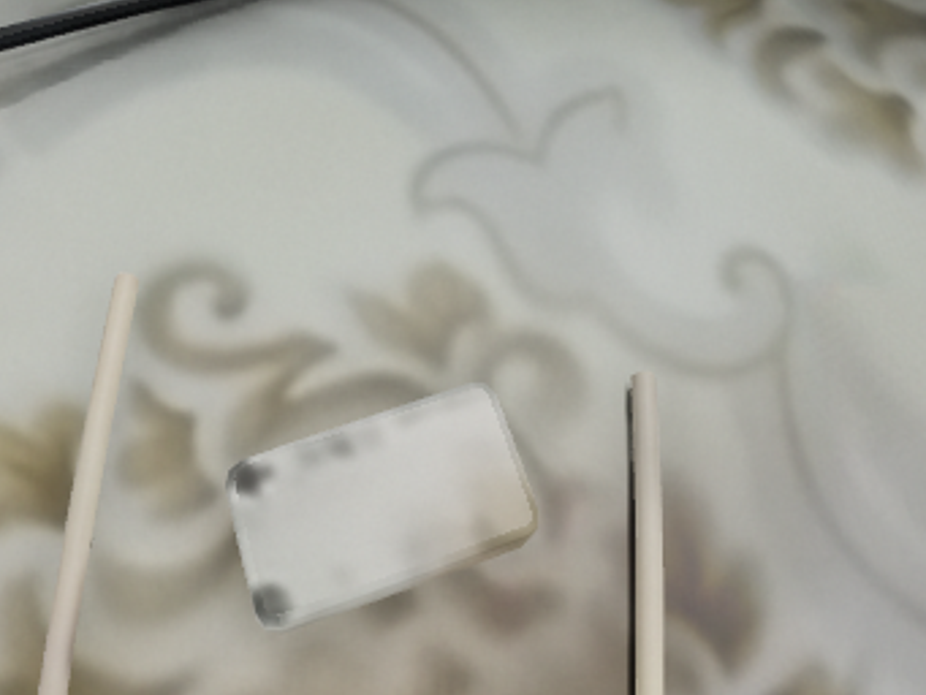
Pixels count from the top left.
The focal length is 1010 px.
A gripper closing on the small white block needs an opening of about 1.0 in.
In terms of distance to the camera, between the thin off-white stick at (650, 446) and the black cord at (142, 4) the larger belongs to the black cord.
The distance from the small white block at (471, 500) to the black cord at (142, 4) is 4.4 in.
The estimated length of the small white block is 1.6 in.
